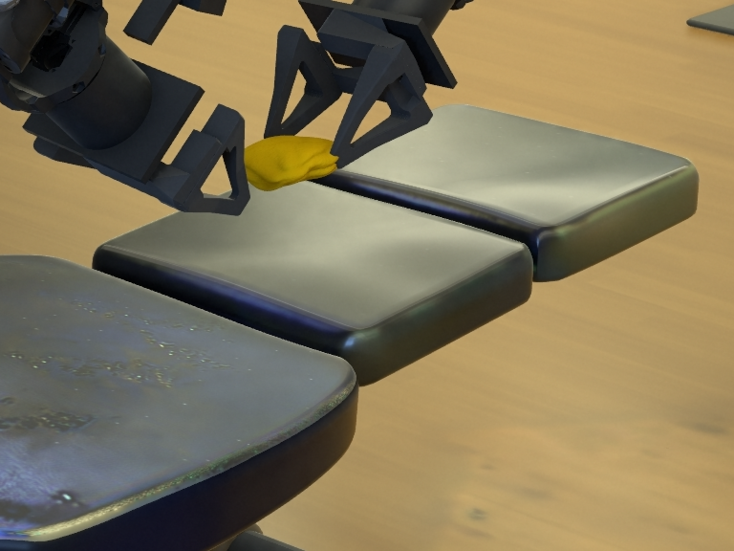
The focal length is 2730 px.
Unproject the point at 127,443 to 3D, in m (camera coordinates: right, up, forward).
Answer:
(-0.135, -0.095, 1.548)

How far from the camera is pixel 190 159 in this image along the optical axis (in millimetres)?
1592

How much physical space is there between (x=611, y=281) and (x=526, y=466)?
58.9 cm

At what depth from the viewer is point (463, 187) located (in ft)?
6.594

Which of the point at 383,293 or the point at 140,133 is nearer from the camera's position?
the point at 140,133

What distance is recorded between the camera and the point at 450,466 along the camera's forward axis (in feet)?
8.851

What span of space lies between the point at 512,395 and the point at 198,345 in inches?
46.99

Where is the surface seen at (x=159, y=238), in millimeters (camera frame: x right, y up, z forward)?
(-144, 25, 1894)

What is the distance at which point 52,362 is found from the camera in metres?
1.670

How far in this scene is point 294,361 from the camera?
171.6 centimetres

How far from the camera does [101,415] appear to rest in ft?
5.215

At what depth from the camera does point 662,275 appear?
3.288m

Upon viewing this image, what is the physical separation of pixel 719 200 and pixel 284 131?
1.853 m

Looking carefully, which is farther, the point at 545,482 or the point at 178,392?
the point at 545,482

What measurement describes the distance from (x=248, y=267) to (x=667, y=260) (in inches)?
61.50

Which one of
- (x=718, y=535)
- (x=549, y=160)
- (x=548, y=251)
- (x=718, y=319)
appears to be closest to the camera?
(x=548, y=251)

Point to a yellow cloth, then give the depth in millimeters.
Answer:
(308, 156), 1755 millimeters

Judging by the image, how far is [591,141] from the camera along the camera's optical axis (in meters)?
2.121
